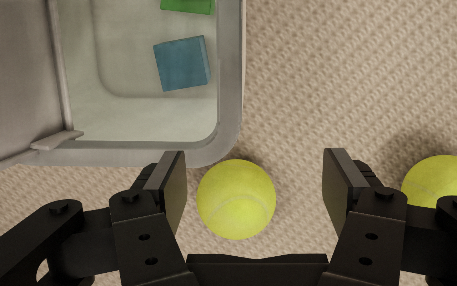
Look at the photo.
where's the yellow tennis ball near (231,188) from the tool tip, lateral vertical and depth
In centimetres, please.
left 1.4, then down 7.2, then forward 13.4
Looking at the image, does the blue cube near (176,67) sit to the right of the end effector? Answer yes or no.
no
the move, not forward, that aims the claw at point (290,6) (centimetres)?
right 3.0, then up 5.9
